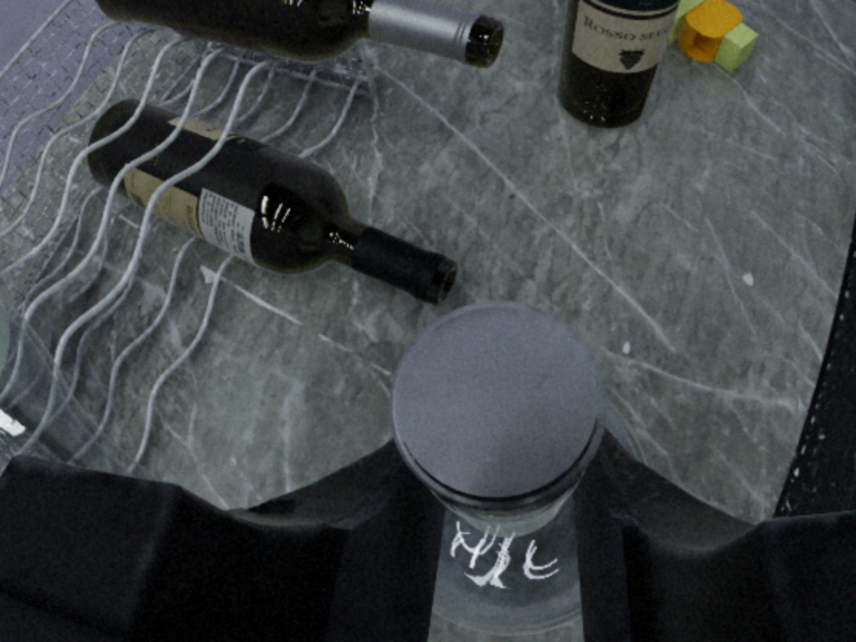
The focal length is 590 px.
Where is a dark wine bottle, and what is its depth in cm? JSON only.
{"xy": [273, 207], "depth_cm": 31.7}
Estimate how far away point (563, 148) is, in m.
0.43
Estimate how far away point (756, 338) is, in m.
0.38
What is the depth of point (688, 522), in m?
0.07
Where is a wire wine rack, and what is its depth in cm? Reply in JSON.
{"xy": [110, 298], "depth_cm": 26.4}
